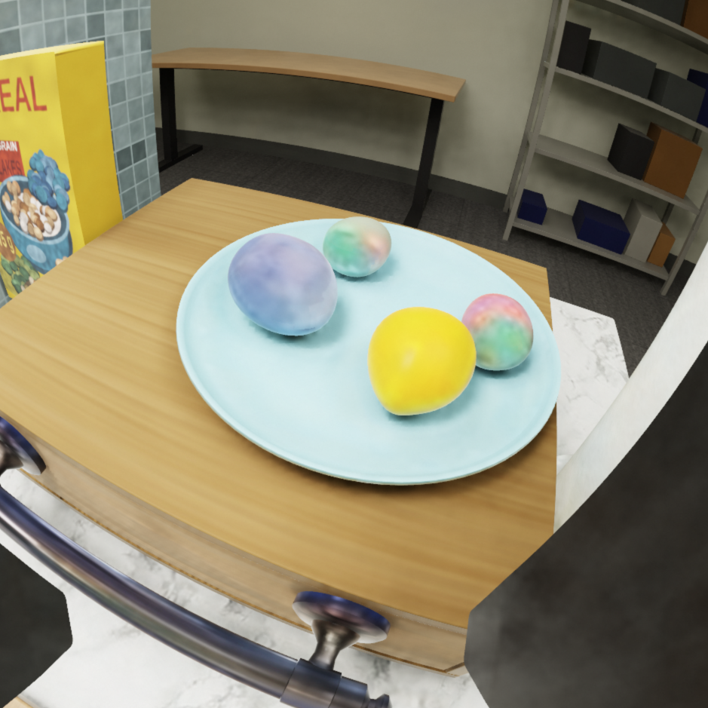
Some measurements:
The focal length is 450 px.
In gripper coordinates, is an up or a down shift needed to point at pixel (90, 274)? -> Up.
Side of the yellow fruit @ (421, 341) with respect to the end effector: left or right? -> Right.
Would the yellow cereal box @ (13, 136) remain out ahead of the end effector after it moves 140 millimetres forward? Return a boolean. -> True
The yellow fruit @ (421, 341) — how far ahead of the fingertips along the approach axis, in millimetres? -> 143 millimetres.
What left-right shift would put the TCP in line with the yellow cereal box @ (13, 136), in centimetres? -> Left: 26.4 centimetres.
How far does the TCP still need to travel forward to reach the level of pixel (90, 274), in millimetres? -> 252 millimetres.
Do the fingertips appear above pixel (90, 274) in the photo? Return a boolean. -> False.
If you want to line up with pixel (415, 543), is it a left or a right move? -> Right.
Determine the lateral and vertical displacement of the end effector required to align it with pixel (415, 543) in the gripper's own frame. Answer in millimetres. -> Right: 56 millimetres and down: 27 millimetres.
